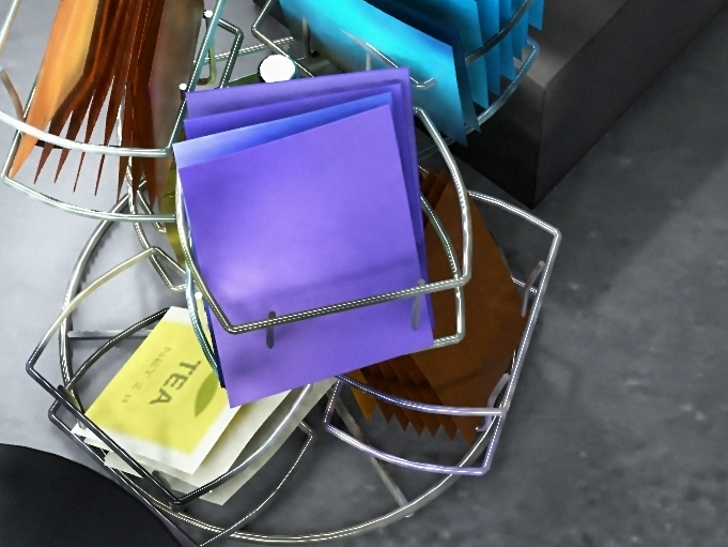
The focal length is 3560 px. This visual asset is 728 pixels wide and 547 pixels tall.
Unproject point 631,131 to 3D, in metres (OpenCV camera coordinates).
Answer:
(0.092, -0.049, 1.227)

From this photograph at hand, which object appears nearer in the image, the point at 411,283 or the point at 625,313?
the point at 411,283

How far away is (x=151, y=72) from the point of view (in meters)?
1.02

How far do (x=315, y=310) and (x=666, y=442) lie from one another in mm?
209

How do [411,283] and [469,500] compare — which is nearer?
[411,283]

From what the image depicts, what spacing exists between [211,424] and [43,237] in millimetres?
120

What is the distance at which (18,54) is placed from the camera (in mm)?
1242

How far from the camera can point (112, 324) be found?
1192 mm

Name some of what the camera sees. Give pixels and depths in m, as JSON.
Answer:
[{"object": "wire tea rack", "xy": [491, 428], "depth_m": 1.168}, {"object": "orange tea bags", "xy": [79, 18], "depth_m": 1.035}]

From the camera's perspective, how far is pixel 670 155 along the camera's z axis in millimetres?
1222

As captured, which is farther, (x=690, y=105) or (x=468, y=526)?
(x=690, y=105)

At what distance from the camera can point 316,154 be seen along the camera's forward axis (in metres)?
1.01

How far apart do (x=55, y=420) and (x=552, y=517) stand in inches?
6.53

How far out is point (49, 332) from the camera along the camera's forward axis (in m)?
1.14

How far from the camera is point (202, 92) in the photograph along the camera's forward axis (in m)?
1.02

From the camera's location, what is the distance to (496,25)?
3.415ft

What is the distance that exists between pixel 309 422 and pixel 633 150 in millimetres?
151

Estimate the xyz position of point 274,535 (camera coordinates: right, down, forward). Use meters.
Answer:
(-0.029, 0.085, 1.150)
